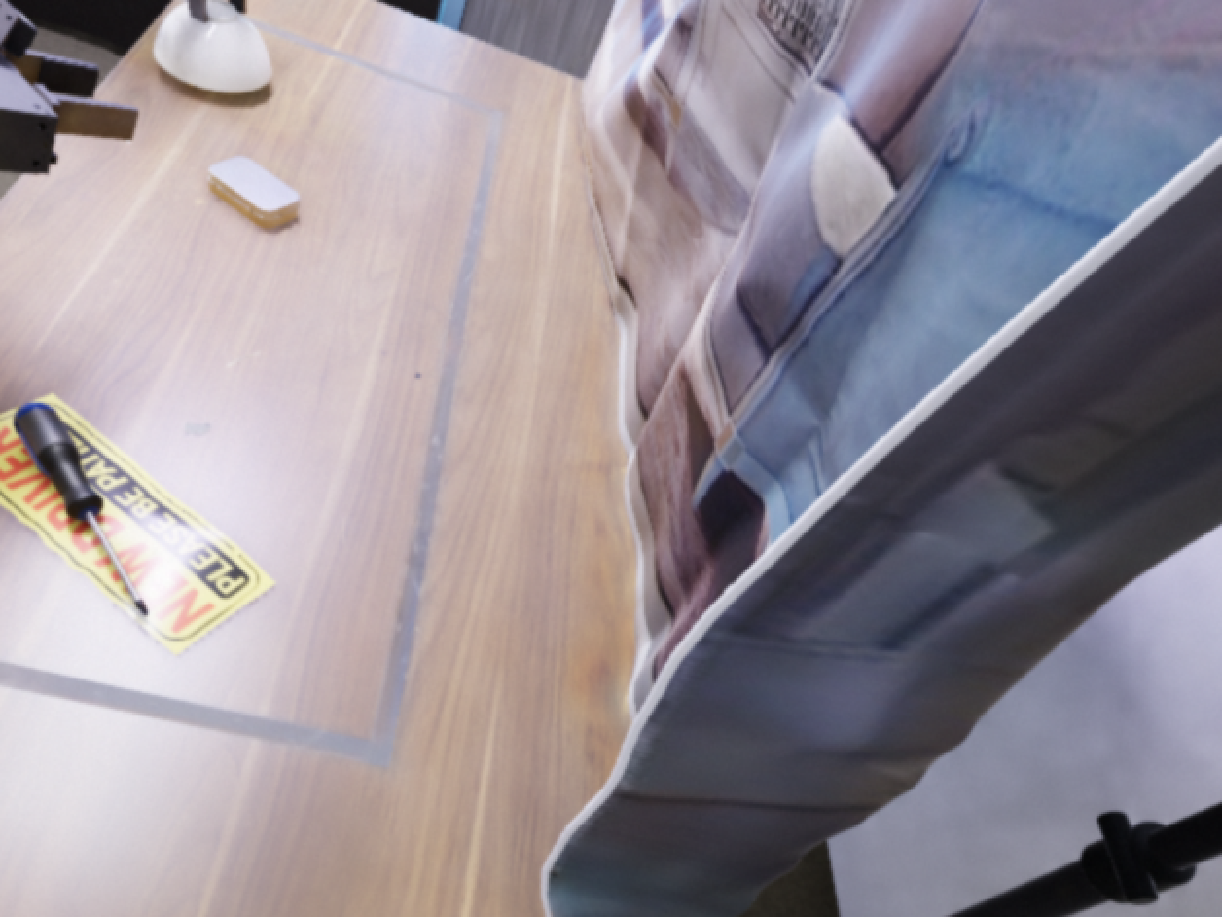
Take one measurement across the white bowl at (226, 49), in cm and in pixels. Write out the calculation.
True size: about 10.5 cm
Edge pixels: (198, 87), (236, 9)
Apparent size = sqrt((236 - 198)^2 + (87 - 9)^2) = 87 px
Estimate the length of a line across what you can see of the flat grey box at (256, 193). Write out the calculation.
True size: about 10.1 cm
Edge pixels: (215, 163), (292, 219)
Apparent size = sqrt((292 - 215)^2 + (219 - 163)^2) = 95 px
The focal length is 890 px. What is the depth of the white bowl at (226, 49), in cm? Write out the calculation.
Distance from the camera = focal length * true size / apparent size = 890 * 10.5 / 87 = 107.4 cm
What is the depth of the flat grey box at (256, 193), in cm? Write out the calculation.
Distance from the camera = focal length * true size / apparent size = 890 * 10.1 / 95 = 94.6 cm
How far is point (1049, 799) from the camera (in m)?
1.329
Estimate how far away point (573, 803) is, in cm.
69.7
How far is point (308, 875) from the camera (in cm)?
60.5
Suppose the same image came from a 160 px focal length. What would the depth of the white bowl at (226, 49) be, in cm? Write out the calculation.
Distance from the camera = focal length * true size / apparent size = 160 * 10.5 / 87 = 19.3 cm
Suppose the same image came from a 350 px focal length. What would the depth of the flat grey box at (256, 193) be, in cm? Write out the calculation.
Distance from the camera = focal length * true size / apparent size = 350 * 10.1 / 95 = 37.2 cm
